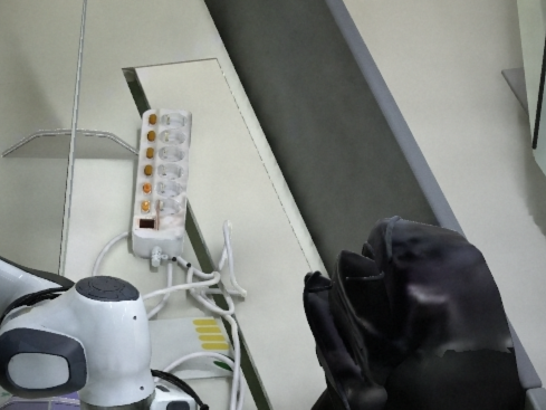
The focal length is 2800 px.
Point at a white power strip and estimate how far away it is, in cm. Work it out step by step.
Pixel: (166, 190)
Edges: (136, 185), (187, 189)
Size in the image = sqrt((187 - 136)^2 + (189 - 185)^2) = 51 px
Physical size: about 7.3 cm
Depth = focal length * physical size / size in the image = 2800 * 7.3 / 51 = 400.8 cm
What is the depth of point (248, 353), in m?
3.76
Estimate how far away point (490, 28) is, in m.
4.42
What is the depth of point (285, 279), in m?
3.88
